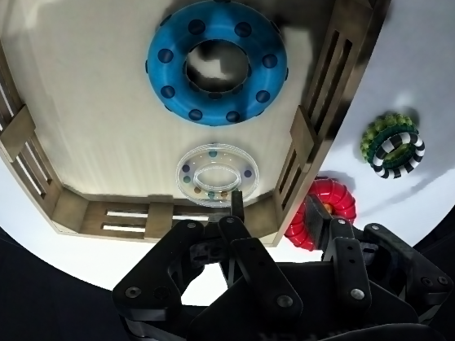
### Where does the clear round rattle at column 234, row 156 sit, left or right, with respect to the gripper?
left

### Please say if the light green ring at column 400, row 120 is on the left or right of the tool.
right

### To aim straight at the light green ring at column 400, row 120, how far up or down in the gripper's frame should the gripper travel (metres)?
0.059 m up

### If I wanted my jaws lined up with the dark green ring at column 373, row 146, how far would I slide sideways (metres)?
0.107 m right

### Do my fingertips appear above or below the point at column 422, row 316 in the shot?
above

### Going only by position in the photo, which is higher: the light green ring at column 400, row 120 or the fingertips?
the light green ring at column 400, row 120

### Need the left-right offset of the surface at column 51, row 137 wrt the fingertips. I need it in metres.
0.214 m left

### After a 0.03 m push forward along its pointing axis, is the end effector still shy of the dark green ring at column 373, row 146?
yes

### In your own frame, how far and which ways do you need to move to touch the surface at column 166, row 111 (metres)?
0.084 m left, 0.056 m up, 0.060 m forward

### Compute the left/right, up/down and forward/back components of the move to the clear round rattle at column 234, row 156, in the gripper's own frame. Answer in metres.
0.026 m left, 0.014 m up, 0.063 m forward

